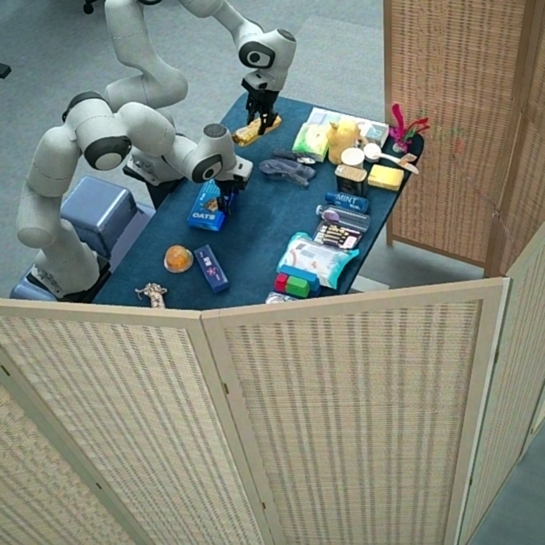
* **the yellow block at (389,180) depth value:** 2.61 meters
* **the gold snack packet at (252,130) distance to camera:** 2.70 meters
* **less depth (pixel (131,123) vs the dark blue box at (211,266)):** Pixel (131,123)
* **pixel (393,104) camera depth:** 2.76 meters
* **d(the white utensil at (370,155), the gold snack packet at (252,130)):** 0.40 meters
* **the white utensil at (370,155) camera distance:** 2.67 meters
